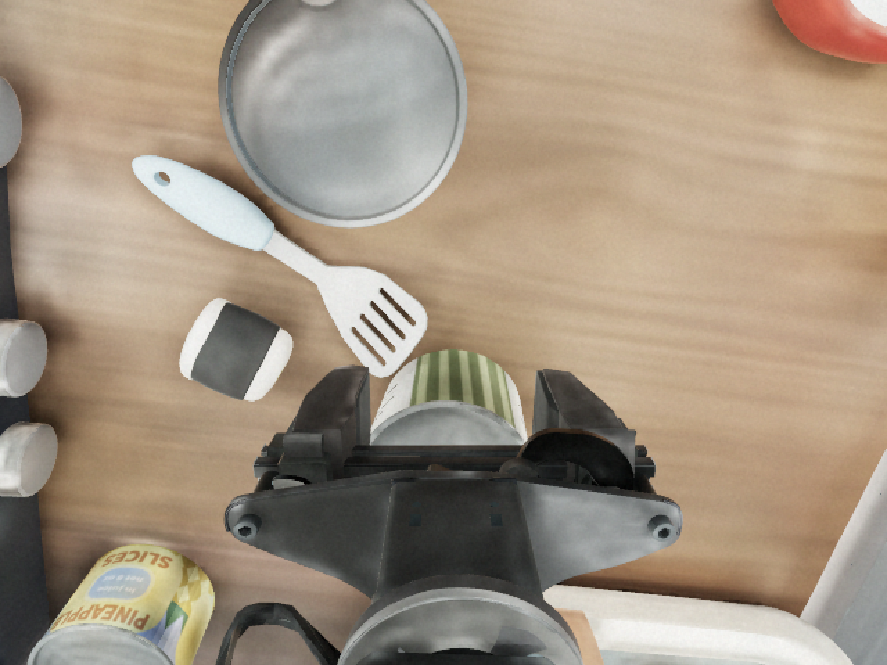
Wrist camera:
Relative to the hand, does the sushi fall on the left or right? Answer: left
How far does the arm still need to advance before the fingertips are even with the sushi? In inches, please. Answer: 1.3 inches
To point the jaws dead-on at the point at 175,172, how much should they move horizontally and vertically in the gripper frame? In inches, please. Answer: 3.9 inches to the left; 2.7 inches up
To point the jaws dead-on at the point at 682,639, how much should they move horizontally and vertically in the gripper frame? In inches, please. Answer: 4.3 inches to the right; 5.7 inches down
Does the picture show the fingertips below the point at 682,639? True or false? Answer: false
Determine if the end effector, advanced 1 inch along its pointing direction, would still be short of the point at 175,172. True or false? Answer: true
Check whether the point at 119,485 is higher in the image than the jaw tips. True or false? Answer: false
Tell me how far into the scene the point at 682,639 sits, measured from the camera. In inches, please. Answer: 11.3 inches
